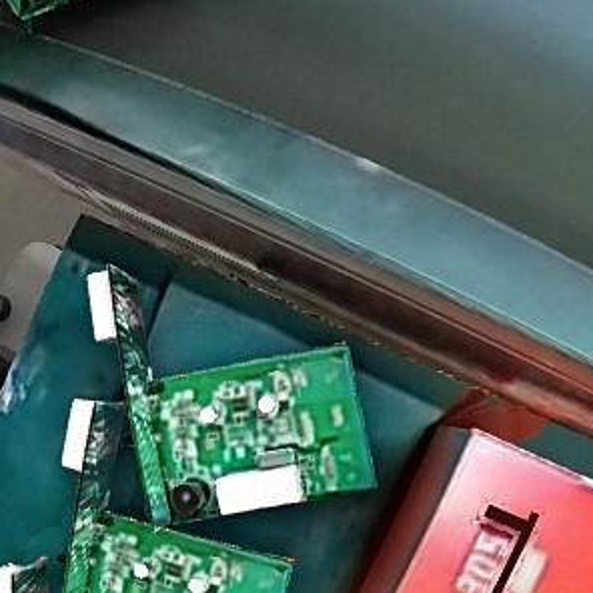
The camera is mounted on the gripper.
I'd like the distance from the camera to the green circuit board near 191,581.
[A] 17.2 inches
[B] 8.7 inches
-> [B] 8.7 inches
I'd like the distance from the camera to the point at 583,53.
[A] 1.9 inches
[B] 4.1 inches
[C] 18.3 inches
[D] 8.7 inches
-> [D] 8.7 inches
I'd like the distance from the camera to the point at 321,441.
[A] 9.2 inches
[B] 13.5 inches
-> [A] 9.2 inches
I'd like the distance from the camera to the point at 67,583.
[A] 13.7 inches
[B] 22.7 inches
[C] 8.3 inches
-> [C] 8.3 inches
I'd like the distance from the camera to the point at 557,561.
[A] 4.0 inches
[B] 6.3 inches
-> [B] 6.3 inches
I'd like the distance from the camera to the point at 475,101.
[A] 16.8 inches
[B] 63.3 inches
[C] 32.6 inches
[D] 8.6 inches
-> [D] 8.6 inches
is the point at 217,589 further away than 20 inches from cam
[A] Yes
[B] No
-> [B] No
